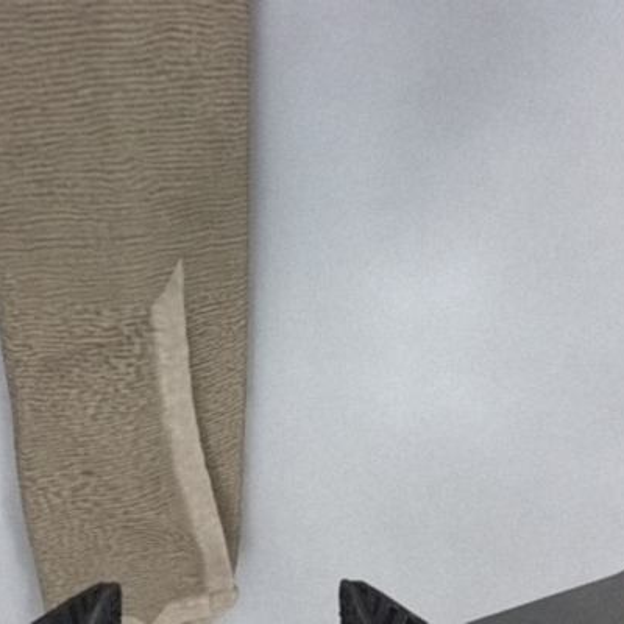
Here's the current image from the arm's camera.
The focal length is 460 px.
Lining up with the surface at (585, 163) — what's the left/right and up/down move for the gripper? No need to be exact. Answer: Right by 6 in, then up by 3 in
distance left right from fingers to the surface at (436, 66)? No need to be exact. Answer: Right by 3 in
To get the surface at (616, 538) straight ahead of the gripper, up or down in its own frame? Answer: Down
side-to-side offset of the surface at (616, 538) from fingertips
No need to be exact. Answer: Right by 10 in
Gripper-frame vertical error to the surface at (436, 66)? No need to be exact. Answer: Up by 5 in
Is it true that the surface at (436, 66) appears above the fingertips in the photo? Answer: Yes
